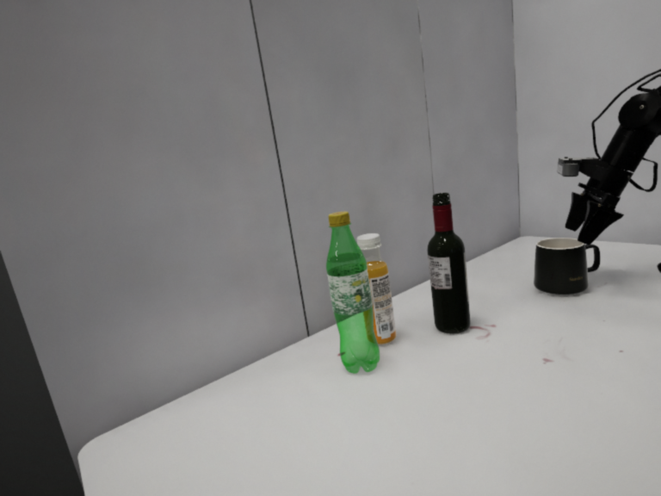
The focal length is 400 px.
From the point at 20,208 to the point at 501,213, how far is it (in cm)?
109.8

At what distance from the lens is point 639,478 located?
0.365 meters

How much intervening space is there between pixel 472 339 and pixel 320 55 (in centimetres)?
56.6

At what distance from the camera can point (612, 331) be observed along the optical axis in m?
0.615

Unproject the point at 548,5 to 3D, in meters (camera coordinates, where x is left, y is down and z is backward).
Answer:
(-0.559, -0.621, -1.017)

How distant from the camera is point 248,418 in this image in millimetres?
542

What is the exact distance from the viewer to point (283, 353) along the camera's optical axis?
71.0cm

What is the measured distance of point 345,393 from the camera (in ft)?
1.847

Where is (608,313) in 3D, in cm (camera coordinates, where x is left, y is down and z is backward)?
(-46.8, 11.1, -66.9)

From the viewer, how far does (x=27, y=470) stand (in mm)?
1240

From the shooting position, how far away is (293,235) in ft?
2.381

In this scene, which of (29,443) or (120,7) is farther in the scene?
(29,443)

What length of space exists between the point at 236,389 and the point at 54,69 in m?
0.500

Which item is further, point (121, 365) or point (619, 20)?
point (619, 20)

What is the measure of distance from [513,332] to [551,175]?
655mm

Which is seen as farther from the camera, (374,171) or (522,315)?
(374,171)

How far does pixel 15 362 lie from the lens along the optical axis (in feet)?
3.924
